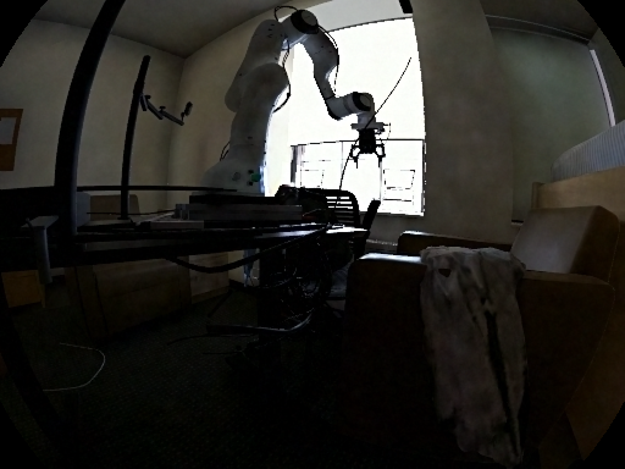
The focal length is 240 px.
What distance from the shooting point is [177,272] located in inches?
54.49

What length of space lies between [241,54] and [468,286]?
8.514ft

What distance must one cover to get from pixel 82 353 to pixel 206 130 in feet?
7.211

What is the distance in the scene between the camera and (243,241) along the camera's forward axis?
14.32 inches

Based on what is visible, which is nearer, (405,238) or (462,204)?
(405,238)

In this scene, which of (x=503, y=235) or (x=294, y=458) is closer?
(x=294, y=458)

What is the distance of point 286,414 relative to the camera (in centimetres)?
68.0

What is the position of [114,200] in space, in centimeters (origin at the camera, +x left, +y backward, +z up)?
(148.3, -138.9, 25.1)

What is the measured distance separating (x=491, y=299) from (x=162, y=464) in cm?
100.8

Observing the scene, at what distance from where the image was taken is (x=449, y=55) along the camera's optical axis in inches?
41.73

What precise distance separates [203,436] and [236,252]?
1.596m

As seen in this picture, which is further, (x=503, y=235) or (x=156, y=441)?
(x=503, y=235)

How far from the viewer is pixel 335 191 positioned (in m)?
1.331

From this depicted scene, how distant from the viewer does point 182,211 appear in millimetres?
508

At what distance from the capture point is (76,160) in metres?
0.179

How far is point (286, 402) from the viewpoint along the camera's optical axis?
74.2cm

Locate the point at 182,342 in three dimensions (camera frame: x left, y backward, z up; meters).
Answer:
(0.741, -1.160, -0.616)

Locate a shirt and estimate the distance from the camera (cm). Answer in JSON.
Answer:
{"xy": [494, 415], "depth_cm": 26.3}
